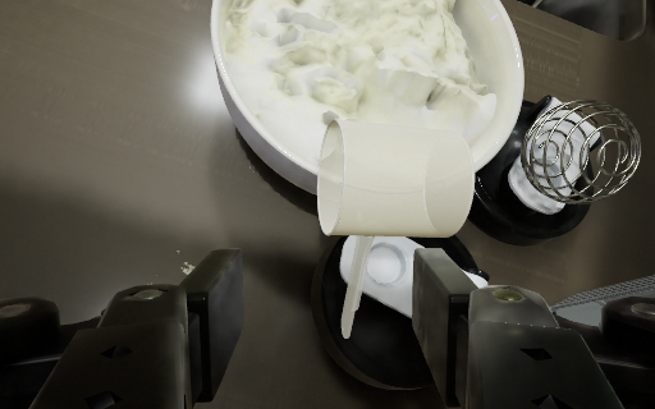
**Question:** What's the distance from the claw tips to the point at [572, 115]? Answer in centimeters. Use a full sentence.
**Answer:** From the end effector fingertips to the point at [572, 115] it is 22.2 cm.

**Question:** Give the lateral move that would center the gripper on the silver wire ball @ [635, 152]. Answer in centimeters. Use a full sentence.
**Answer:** Relative to the jaws, the side-to-side position of the silver wire ball @ [635, 152] is 14.1 cm right.

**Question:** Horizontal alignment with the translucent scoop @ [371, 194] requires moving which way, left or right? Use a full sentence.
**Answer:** Relative to my fingers, the translucent scoop @ [371, 194] is on my right.

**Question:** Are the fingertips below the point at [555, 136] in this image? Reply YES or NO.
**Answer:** YES.

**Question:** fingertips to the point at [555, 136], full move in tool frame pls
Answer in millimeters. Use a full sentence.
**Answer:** In gripper coordinates, the offset from the fingertips to the point at [555, 136] is 132 mm right, 38 mm up and 154 mm forward.

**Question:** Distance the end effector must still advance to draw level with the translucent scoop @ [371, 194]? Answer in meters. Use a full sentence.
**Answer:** Counting only the direction the gripper points, the translucent scoop @ [371, 194] is ahead of the jaw tips by 0.043 m.

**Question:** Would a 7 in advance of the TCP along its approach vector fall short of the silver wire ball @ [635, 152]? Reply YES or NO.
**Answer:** NO

